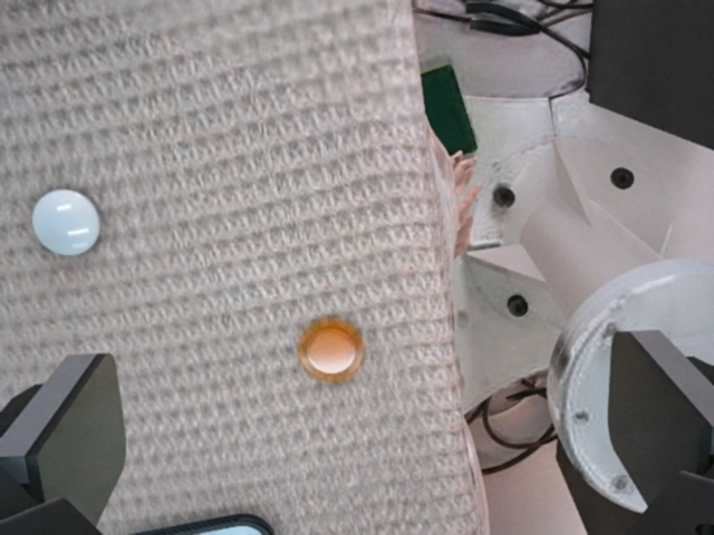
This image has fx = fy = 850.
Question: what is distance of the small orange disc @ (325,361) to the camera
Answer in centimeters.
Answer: It's roughly 38.1 cm from the lens.

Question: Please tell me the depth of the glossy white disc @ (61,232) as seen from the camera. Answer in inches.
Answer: Close to 14.3 in.

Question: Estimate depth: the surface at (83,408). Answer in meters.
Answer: 0.127 m or so.

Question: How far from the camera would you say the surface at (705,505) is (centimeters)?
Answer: Approximately 8.2 cm.

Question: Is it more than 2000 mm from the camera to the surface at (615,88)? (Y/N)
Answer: N

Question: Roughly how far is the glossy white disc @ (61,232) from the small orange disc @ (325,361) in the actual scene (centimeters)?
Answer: Roughly 12.8 cm.

